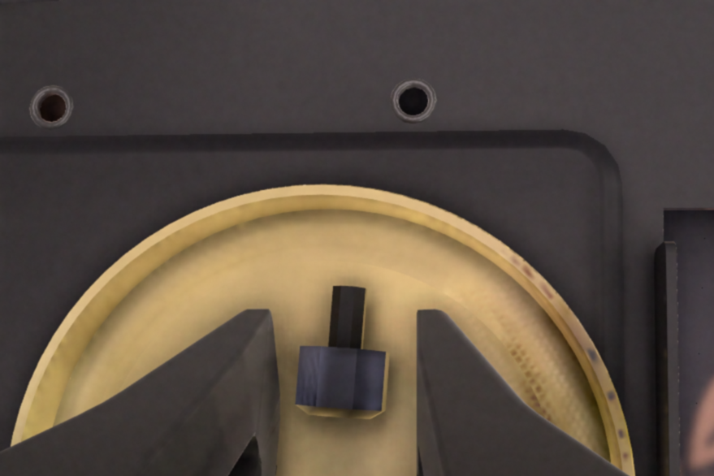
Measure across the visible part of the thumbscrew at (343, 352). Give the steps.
Actual size ≈ 1.5 cm
Edge pixels: (339, 417), (349, 286)
Apparent size = sqrt((349 - 339)^2 + (417 - 286)^2) = 131 px
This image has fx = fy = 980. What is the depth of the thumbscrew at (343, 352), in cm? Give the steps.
Depth = focal length * actual size / apparent size = 980 * 1.5 / 131 = 11.2 cm
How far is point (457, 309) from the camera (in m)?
0.115
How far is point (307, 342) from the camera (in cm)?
11.6
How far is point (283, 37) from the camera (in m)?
0.123
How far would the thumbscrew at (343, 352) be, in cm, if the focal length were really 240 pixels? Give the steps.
Depth = focal length * actual size / apparent size = 240 * 1.5 / 131 = 2.7 cm
